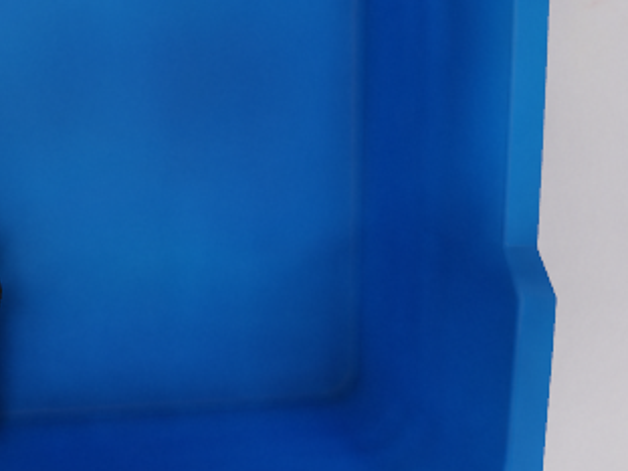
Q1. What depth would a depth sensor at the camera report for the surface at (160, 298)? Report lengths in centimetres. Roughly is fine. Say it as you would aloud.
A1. thirty-one centimetres

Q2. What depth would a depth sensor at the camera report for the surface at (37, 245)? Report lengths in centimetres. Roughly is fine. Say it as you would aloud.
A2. thirty centimetres

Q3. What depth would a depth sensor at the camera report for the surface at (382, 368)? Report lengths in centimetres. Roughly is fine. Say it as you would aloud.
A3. thirty-two centimetres

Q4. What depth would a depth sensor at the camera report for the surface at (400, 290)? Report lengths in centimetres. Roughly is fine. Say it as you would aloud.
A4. thirty-one centimetres

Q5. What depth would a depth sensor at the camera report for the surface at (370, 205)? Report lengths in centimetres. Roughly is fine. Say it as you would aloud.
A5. thirty-two centimetres

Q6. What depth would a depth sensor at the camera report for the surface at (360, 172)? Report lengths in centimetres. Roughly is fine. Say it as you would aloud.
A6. thirty-three centimetres

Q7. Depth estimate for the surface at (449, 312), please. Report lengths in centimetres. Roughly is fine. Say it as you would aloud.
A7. twenty-nine centimetres

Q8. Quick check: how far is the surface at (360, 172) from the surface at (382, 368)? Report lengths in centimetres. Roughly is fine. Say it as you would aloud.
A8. six centimetres

